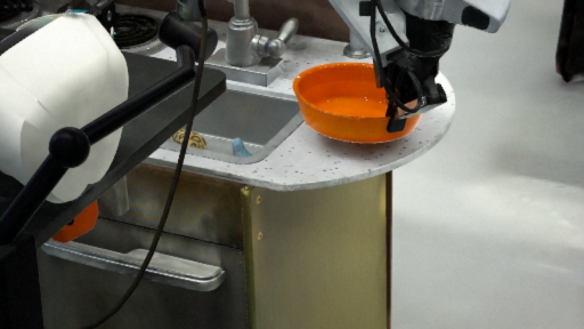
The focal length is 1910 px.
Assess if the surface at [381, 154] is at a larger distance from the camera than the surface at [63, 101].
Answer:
Yes
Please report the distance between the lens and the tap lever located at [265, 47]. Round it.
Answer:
2.4 m
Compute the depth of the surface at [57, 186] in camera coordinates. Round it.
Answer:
1.7 m
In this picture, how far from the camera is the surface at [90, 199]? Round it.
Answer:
1.8 m
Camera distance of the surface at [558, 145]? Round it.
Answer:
3.5 m
